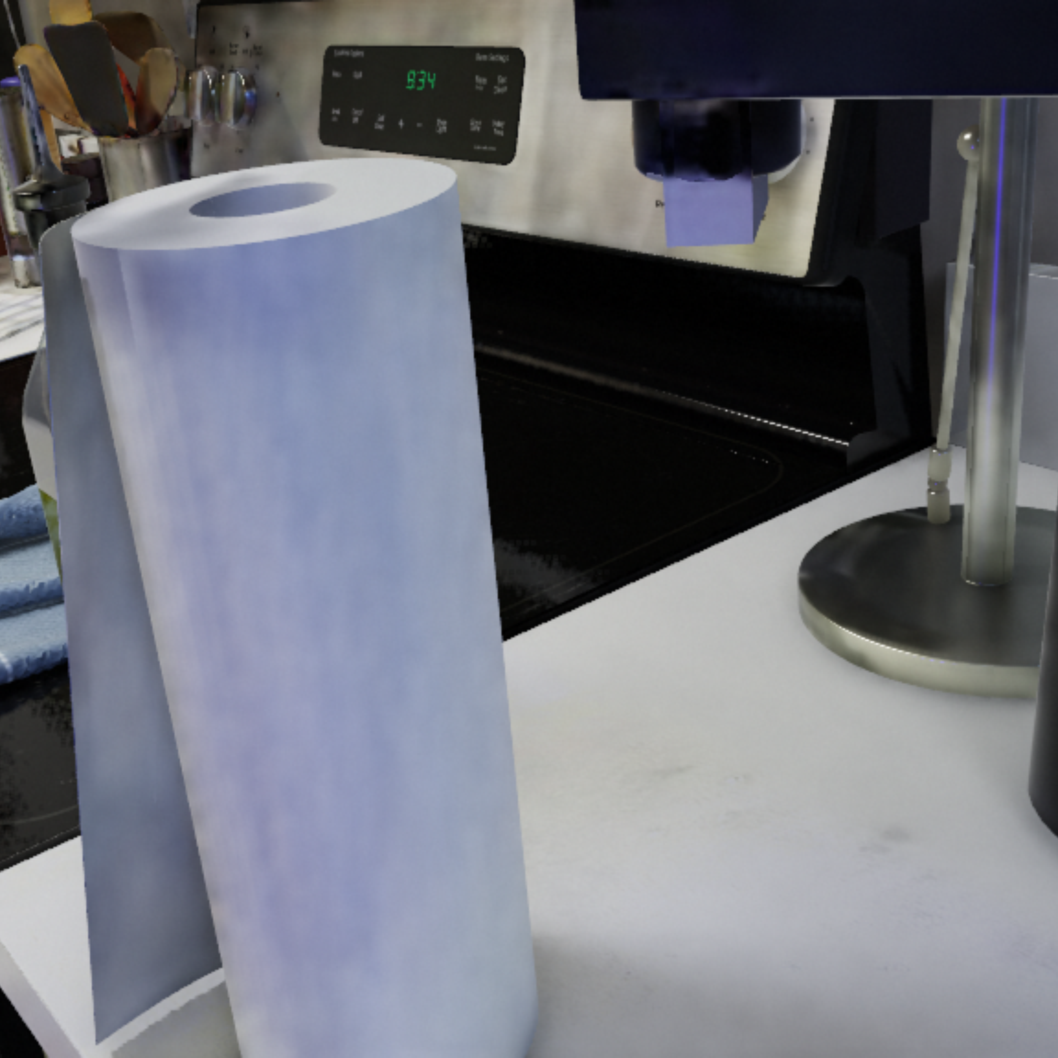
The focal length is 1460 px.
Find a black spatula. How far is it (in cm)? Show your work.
Position in the image: (96, 96)
Edges: (73, 26), (109, 135)
Size in pixels = √((109 - 73)² + (135 - 26)²) = 115 px
Actual size ≈ 10.5 cm
Depth = focal length × actual size / size in pixels = 1460 × 10.5 / 115 = 133.3 cm
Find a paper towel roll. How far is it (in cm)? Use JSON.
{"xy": [340, 498], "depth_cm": 36.9}
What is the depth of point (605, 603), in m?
0.750
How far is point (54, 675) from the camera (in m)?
0.766
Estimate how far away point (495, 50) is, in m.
0.982
